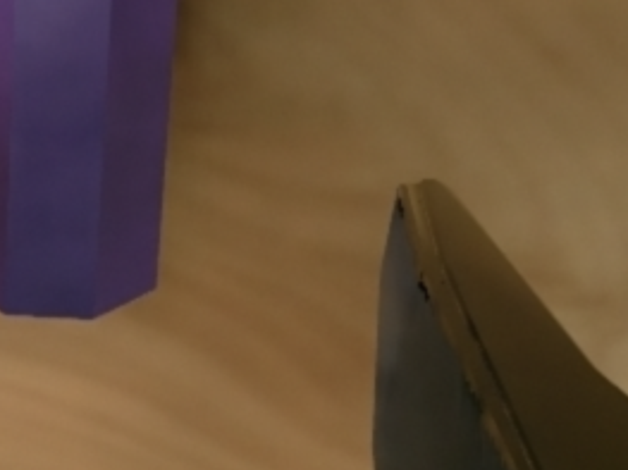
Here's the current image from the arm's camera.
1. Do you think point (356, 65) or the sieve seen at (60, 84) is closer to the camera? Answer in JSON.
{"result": "sieve seen at (60, 84)"}
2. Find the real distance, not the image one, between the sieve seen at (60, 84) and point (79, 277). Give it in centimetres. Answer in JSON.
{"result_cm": 1.6}
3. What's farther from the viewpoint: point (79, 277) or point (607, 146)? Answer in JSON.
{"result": "point (607, 146)"}
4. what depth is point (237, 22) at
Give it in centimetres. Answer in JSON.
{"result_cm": 17.2}
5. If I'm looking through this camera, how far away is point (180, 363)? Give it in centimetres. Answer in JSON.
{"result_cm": 18.9}
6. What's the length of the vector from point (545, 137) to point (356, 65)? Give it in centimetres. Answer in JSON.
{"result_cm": 1.8}
